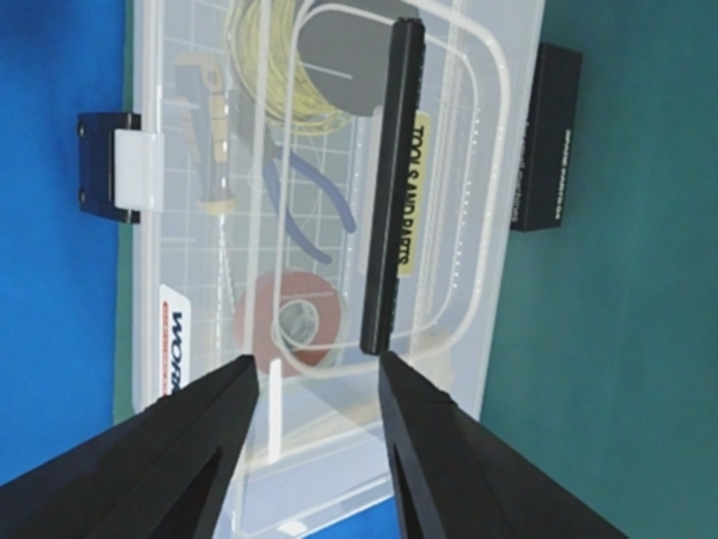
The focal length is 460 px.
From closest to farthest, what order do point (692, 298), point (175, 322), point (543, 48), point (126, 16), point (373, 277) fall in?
1. point (373, 277)
2. point (175, 322)
3. point (126, 16)
4. point (543, 48)
5. point (692, 298)

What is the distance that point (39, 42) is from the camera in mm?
226

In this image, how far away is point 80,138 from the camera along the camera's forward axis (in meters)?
0.223

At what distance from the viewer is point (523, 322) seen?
47.7 cm

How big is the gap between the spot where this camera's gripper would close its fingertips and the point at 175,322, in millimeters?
84

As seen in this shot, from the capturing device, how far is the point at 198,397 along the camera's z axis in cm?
9.2

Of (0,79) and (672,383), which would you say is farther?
(672,383)

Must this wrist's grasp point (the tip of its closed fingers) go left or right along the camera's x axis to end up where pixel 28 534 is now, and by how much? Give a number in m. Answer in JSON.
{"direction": "left", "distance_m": 0.029}

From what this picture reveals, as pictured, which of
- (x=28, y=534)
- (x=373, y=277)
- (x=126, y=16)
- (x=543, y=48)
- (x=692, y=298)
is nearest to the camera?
(x=28, y=534)

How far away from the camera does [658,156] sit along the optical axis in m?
0.377

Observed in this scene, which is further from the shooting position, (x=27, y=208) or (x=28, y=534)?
(x=27, y=208)

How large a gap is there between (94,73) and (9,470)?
22.2 centimetres

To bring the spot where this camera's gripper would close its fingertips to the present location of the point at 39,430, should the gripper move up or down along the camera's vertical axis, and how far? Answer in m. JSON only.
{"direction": "down", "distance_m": 0.068}

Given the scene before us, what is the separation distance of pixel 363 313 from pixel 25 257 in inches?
7.69

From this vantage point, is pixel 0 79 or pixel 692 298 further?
pixel 692 298

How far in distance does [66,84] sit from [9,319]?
12.5cm

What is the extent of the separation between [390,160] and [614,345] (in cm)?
37.9

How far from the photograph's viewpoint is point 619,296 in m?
0.418

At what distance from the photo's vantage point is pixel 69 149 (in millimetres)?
242

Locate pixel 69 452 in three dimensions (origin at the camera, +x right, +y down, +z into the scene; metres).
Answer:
(-0.046, 0.029, 0.073)

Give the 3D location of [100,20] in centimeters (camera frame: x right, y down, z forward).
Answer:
(-13.4, -12.9, 23.9)

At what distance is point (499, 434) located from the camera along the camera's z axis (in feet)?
1.720

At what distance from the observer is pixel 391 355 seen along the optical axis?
0.113m

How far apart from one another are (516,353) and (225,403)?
0.441m

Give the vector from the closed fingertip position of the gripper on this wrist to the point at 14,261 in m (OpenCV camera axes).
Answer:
(-0.167, -0.027, 0.118)

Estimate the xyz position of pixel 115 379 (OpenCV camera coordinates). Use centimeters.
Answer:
(-14.7, 6.6, 27.8)

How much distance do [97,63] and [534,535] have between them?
0.282 metres
